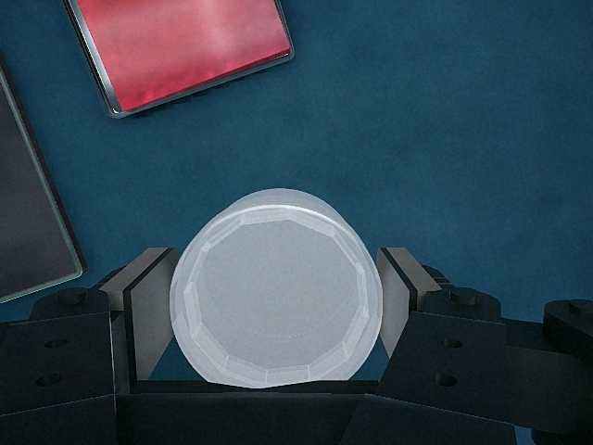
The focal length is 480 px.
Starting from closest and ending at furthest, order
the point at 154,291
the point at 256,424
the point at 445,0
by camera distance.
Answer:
the point at 256,424 < the point at 154,291 < the point at 445,0

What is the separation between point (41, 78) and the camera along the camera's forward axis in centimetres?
18.6

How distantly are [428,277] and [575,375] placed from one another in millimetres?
32

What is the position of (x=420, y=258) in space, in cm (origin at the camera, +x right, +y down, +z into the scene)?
(5.1, 1.5, 19.9)

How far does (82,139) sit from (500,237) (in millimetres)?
172

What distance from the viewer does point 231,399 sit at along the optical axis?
2.22 inches

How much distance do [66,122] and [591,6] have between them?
20.6 centimetres

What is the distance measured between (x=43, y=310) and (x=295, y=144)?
12.6cm

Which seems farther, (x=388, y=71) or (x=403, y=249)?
(x=388, y=71)

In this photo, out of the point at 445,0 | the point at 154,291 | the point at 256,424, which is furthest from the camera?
the point at 445,0

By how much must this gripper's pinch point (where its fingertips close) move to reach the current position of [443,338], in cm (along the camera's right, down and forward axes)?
(2.3, -0.3, -7.0)

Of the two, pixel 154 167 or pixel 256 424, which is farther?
pixel 154 167

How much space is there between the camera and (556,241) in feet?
0.651

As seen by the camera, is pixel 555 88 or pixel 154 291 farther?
pixel 555 88

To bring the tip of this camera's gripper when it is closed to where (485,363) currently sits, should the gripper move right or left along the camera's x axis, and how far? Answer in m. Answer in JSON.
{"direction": "right", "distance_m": 0.025}

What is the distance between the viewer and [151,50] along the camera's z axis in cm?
17.5

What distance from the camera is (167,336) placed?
11.9 cm

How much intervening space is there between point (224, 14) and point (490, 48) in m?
0.101

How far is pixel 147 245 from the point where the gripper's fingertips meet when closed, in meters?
0.089

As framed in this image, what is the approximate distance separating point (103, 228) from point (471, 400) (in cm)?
17.8

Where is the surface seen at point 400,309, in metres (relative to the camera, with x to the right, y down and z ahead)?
(0.022, 0.018, 0.101)

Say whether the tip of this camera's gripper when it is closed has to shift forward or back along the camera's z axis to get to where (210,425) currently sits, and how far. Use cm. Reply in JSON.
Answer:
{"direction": "back", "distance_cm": 7.7}

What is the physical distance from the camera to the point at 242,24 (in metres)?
0.174

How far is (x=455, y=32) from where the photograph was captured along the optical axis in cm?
18.4

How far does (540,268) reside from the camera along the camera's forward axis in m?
0.200

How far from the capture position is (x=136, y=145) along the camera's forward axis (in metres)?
0.191

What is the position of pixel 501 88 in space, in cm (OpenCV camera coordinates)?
(8.0, -5.2, 18.8)
